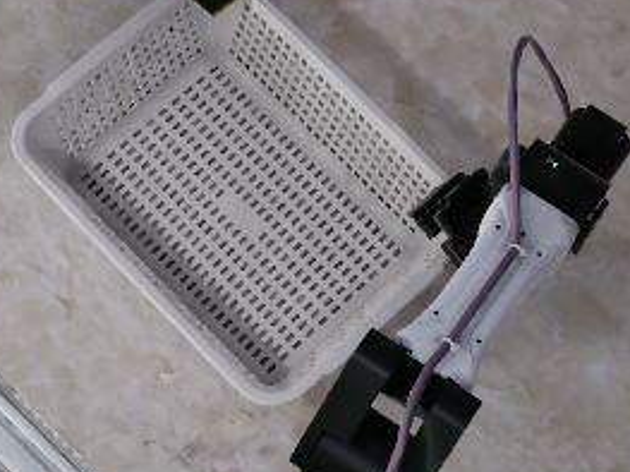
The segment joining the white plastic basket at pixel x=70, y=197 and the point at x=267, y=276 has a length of 0.20m.
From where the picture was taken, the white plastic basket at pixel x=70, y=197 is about 1.60m away.
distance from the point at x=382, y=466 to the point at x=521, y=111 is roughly 0.60m
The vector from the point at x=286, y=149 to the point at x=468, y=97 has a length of 0.18m.
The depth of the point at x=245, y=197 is 1.72m.
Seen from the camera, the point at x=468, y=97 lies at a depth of 1.77m.
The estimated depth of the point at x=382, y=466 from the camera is 1.26m.
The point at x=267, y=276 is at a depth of 1.69m.
